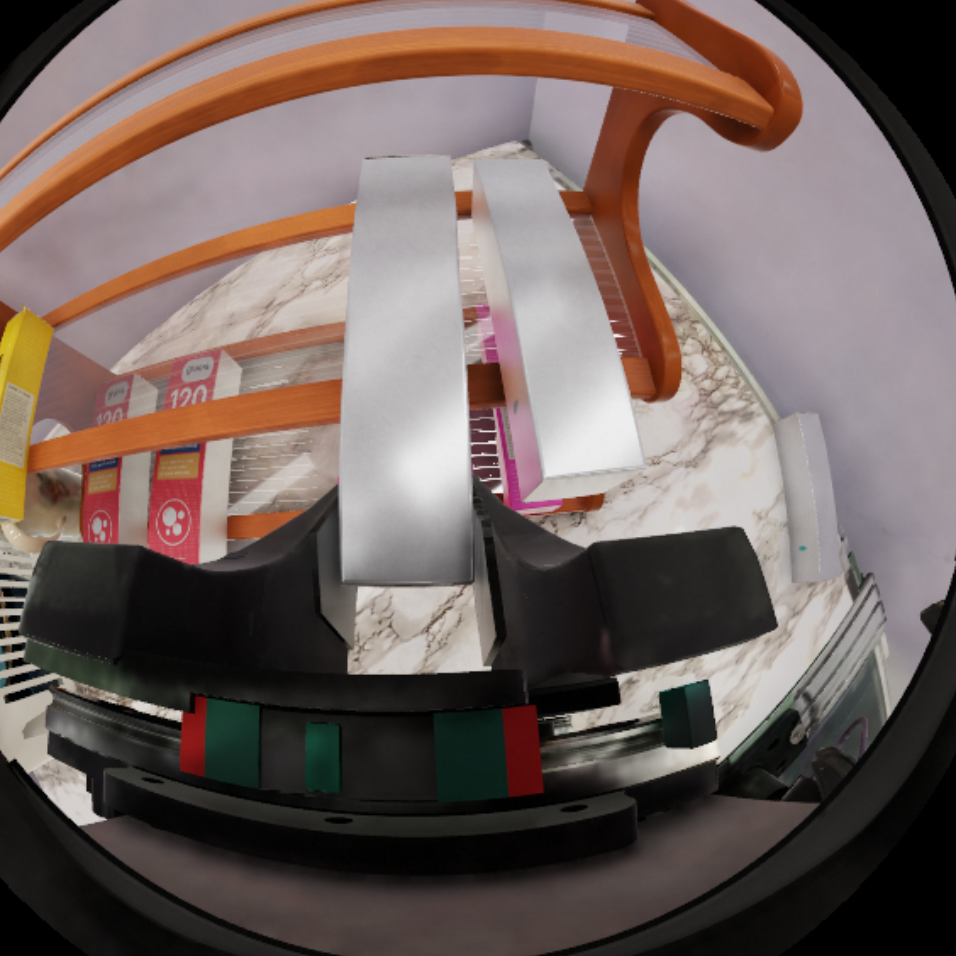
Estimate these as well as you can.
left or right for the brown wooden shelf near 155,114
Left, no doubt.
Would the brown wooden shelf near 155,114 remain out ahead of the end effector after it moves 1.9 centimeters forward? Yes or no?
yes
